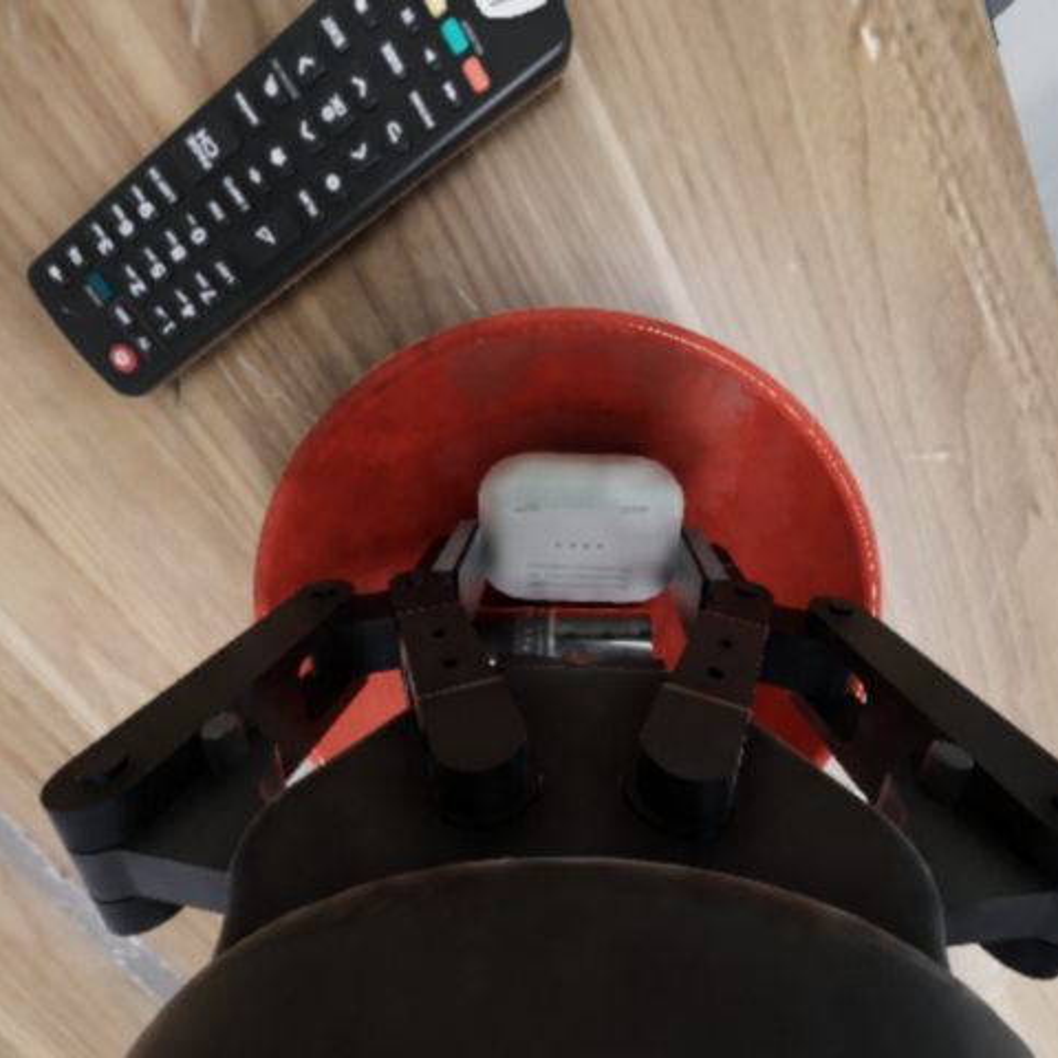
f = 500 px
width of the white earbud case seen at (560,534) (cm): 6
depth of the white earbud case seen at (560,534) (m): 0.14
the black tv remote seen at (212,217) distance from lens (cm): 14
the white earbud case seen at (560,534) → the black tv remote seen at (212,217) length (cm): 13
